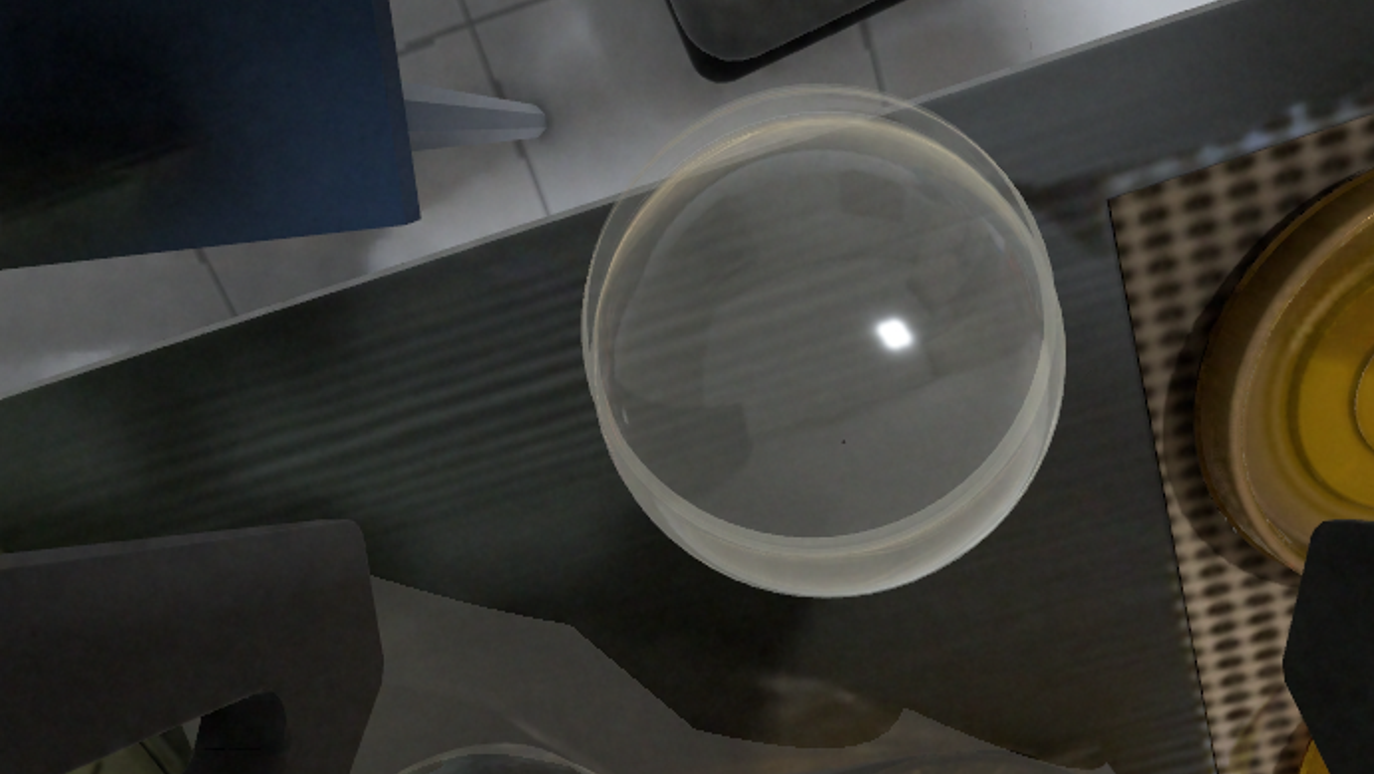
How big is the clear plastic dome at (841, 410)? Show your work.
Real size ≈ 6.6 cm
Opposite edges: (761, 91), (886, 590)
Size in the image = √((886 - 761)² + (590 - 91)²) = 514 px
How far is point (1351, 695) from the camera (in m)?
0.07
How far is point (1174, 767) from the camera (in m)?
0.17
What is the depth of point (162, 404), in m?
0.14
